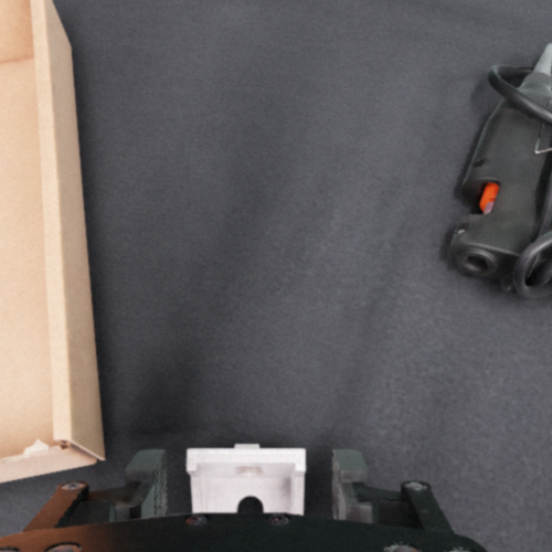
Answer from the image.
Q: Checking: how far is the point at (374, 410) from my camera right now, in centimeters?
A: Looks like 21.5 cm.
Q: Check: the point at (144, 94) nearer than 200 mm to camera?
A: No.
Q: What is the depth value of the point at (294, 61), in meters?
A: 0.290 m.
